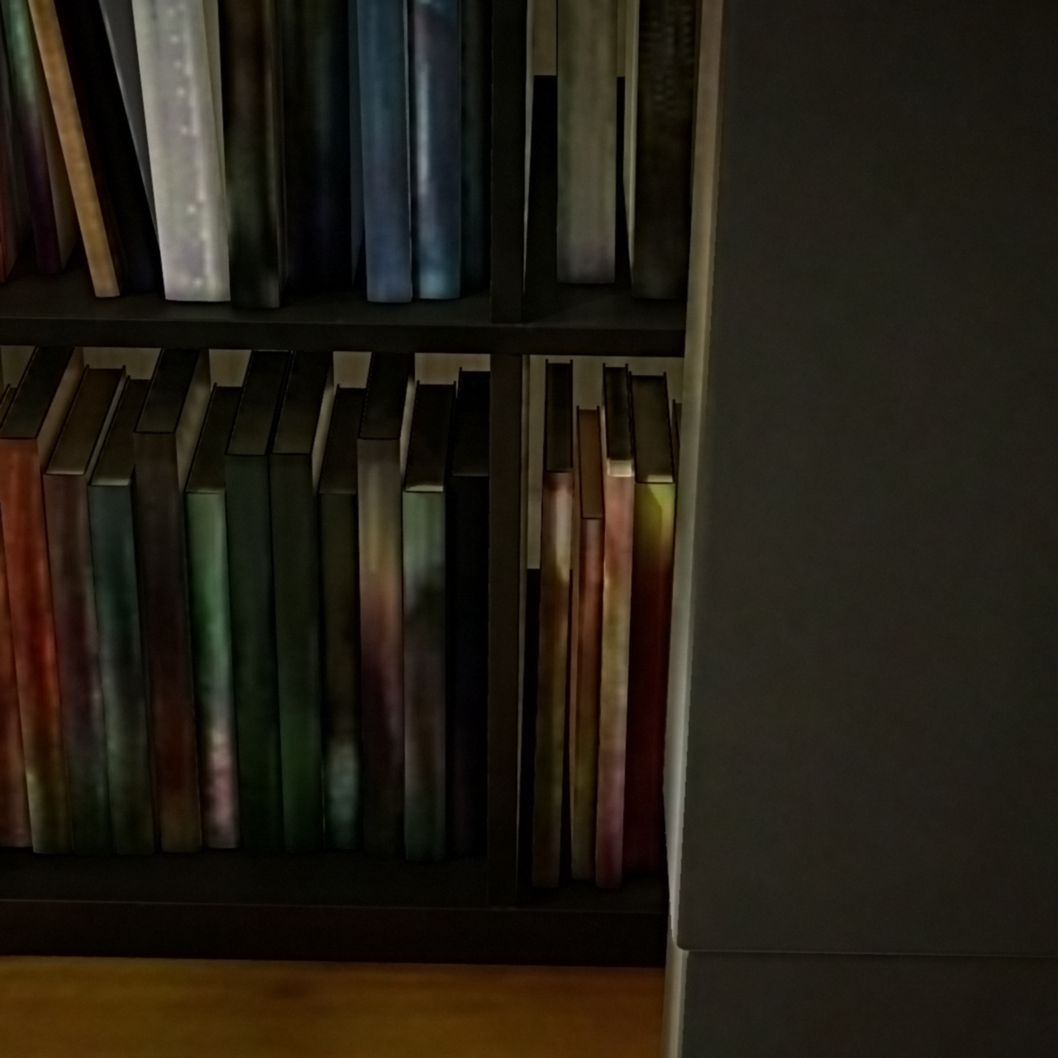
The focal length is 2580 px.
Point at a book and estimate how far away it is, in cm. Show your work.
Position in the image: (75, 624)
Opposite edges: (74, 849), (86, 364)
Span in the image = sqrt((86 - 74)^2 + (849 - 364)^2) = 485 px
Real span: about 27.5 cm
Distance from the camera = focal length * real span / span in the image = 2580 * 27.5 / 485 = 146.3 cm
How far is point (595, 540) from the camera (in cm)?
134.8
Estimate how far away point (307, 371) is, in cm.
144.5
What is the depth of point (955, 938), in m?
0.65
